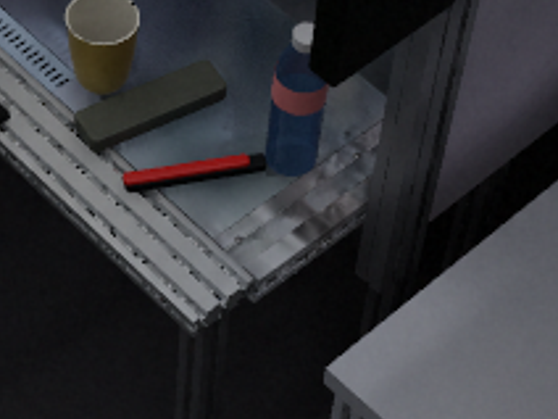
Prompt: Which is the closer of the two, the spot at pixel (x=72, y=272) or the yellow cup located at (x=101, y=35)? Answer in JSON.
Response: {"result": "yellow cup located at (x=101, y=35)"}

Prompt: Which is the closer of the two, the water bottle located at (x=306, y=96) or the spot at pixel (x=361, y=40)? Answer in JSON.
Response: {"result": "spot at pixel (x=361, y=40)"}

Prompt: What is the distance between the camera and the grey case located at (x=119, y=125) (feet)? Answer in JSON.
Response: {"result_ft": 7.0}

